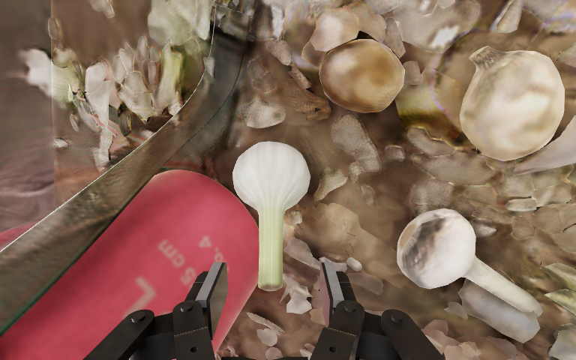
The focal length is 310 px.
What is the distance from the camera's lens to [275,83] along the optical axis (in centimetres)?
23.9

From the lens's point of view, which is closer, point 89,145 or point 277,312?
point 277,312

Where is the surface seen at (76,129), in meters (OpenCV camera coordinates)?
(-0.265, -0.063, 0.384)

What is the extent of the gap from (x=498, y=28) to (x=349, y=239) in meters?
0.172

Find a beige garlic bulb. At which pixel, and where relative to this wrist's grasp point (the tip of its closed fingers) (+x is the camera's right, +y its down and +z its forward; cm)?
(509, 124), offset (10.7, -8.2, -3.9)

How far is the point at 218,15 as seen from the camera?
23.3 cm

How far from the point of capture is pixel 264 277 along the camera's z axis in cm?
18.7

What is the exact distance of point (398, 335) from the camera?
0.118 meters

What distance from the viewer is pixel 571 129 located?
0.146 metres

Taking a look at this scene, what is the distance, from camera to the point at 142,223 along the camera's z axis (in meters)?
0.232

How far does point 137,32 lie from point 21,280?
0.749 feet

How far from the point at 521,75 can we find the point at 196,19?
226 millimetres

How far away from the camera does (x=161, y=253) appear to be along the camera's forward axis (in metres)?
0.222

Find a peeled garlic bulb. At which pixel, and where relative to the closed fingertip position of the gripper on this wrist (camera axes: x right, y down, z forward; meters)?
(273, 182), offset (-0.002, -0.055, 0.038)

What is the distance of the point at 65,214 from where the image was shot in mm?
178

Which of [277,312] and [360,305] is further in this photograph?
[277,312]

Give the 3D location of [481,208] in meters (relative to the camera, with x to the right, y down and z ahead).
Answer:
(0.128, 0.019, 0.203)

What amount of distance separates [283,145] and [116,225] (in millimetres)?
135

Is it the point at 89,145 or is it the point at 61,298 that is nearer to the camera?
the point at 61,298
